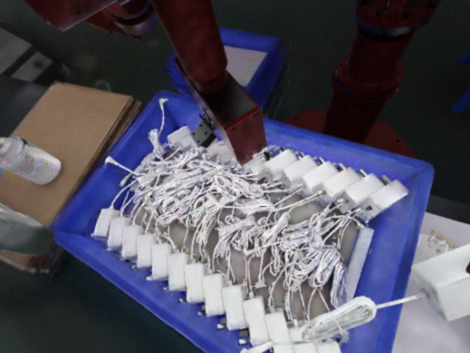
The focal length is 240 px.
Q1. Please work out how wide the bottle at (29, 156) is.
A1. Best guess: 6cm.

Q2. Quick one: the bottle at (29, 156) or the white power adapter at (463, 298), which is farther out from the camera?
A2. I think the bottle.

